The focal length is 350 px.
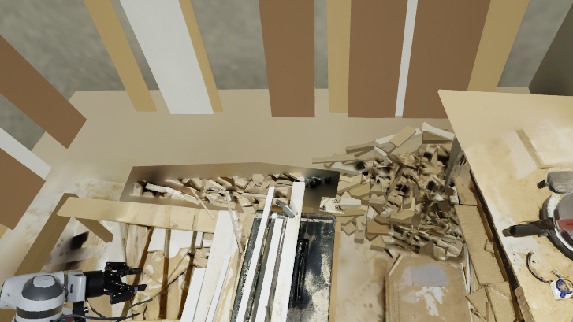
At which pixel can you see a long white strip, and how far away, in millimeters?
[262, 319], 1158 millimeters

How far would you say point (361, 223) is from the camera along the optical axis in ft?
7.08

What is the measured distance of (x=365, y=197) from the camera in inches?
86.03

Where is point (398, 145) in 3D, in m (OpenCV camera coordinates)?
(0.681, -0.095, 2.117)

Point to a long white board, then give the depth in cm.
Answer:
(283, 290), 121.5 cm

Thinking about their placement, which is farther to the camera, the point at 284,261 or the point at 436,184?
the point at 436,184

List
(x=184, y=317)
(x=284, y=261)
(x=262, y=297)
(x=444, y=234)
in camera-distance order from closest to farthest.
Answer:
(x=262, y=297)
(x=284, y=261)
(x=184, y=317)
(x=444, y=234)

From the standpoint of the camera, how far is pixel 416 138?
219.7 centimetres

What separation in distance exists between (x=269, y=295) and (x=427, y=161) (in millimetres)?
1433

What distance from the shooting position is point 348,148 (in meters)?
2.17

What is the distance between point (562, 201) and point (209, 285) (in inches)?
57.42

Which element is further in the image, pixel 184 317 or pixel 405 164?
pixel 405 164

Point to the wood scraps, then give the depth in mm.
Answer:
[409, 163], 2134 mm

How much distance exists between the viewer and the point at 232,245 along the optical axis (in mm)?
1613

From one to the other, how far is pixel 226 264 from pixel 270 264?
0.35 metres

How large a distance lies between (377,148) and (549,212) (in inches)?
38.57

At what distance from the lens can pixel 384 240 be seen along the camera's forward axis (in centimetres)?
210.9

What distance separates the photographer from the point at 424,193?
2.17m

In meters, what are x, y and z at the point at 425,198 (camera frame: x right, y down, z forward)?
(0.847, 0.231, 2.128)

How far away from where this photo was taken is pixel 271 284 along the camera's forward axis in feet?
4.04
